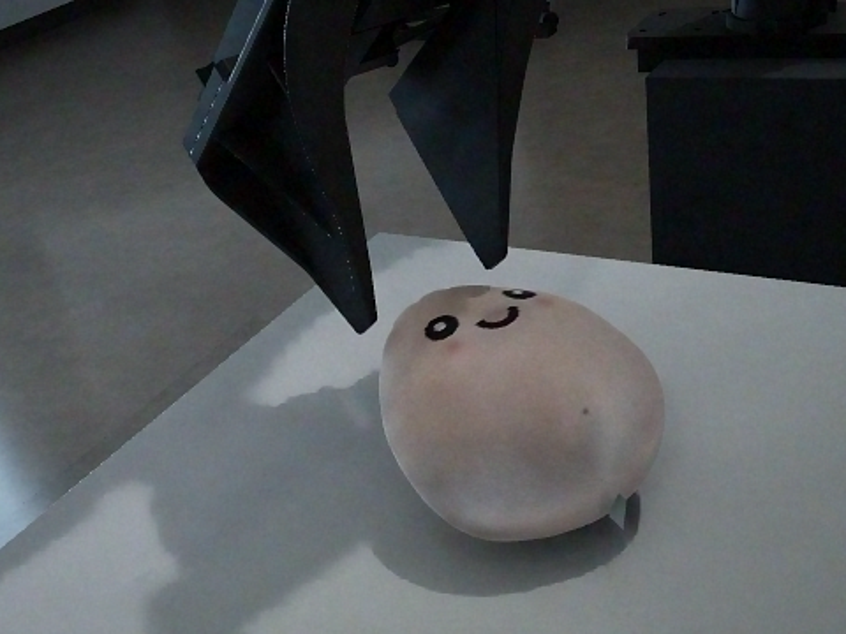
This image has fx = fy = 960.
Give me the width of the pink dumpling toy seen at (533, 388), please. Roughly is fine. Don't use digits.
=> Nine centimetres.
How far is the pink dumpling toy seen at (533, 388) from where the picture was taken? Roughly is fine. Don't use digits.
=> Twenty-nine centimetres.
